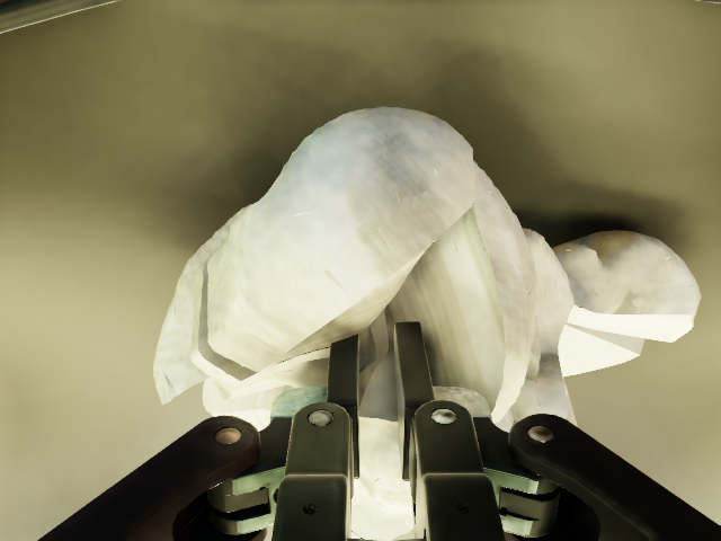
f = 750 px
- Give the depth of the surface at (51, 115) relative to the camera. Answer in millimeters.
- 230 mm
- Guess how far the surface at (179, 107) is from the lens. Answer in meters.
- 0.226 m
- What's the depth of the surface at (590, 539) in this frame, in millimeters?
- 148 mm
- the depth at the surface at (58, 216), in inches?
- 10.4 in
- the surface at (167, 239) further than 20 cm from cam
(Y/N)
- Y
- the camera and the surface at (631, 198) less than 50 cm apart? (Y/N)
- Y
